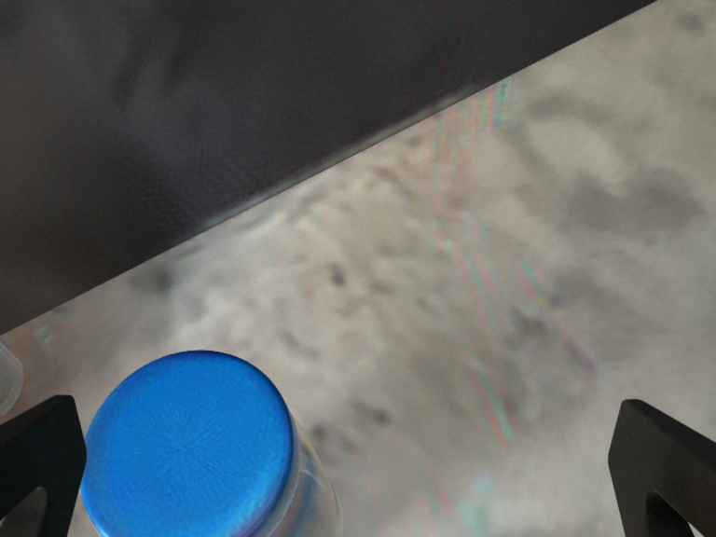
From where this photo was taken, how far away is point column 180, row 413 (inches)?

approximately 7.5 inches

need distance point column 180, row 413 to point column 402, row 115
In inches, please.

approximately 9.9 inches

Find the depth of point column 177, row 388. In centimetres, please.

approximately 19.4 centimetres

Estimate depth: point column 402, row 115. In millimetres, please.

approximately 394 millimetres

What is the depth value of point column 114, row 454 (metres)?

approximately 0.186 metres

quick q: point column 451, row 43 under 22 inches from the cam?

yep

